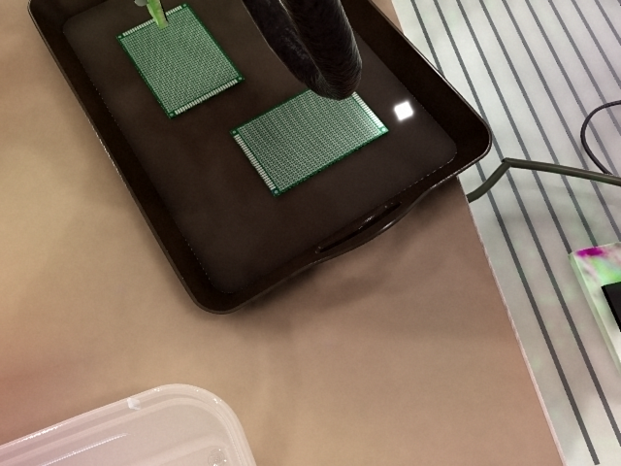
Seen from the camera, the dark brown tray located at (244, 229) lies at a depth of 429 mm.
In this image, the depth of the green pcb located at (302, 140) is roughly 459 mm.
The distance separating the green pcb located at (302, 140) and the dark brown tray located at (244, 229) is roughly 99 mm.
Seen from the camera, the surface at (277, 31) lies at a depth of 309 mm.
